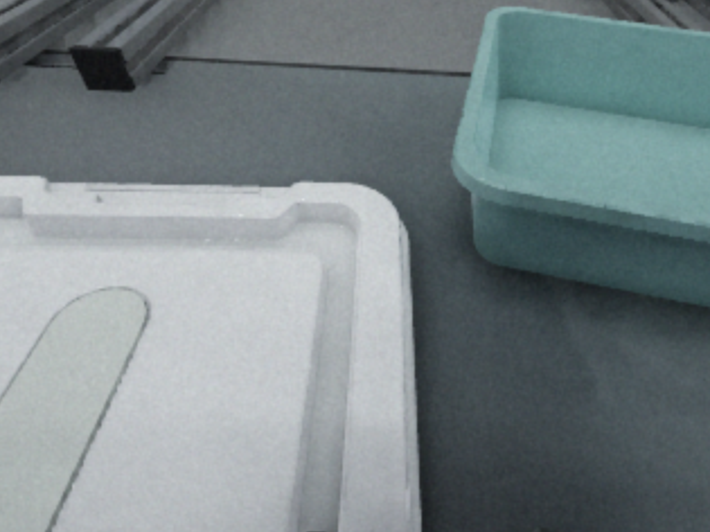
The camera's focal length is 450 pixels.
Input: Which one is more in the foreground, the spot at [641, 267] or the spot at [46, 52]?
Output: the spot at [641, 267]
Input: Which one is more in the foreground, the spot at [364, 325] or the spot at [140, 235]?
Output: the spot at [364, 325]
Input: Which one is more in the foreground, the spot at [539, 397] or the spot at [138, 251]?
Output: the spot at [539, 397]
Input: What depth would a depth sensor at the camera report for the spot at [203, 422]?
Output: 15.5cm
